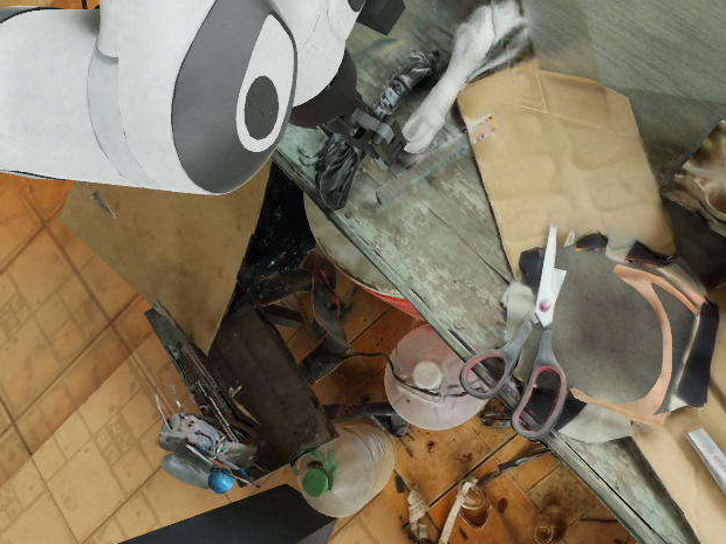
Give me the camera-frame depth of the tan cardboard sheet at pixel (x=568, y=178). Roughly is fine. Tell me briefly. The depth is 51 centimeters.
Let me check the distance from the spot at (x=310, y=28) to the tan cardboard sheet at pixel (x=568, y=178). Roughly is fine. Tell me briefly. Straight line: 28 centimeters.
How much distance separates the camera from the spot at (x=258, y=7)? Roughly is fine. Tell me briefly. 28 centimeters or so.
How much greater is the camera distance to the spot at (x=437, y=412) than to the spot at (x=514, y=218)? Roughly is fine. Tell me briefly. 36 centimeters, approximately.
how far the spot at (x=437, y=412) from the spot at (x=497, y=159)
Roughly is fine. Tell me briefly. Best guess: 47 centimeters.
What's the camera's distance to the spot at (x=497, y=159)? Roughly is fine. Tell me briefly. 53 centimeters, roughly.
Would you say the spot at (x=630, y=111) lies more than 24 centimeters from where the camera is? yes
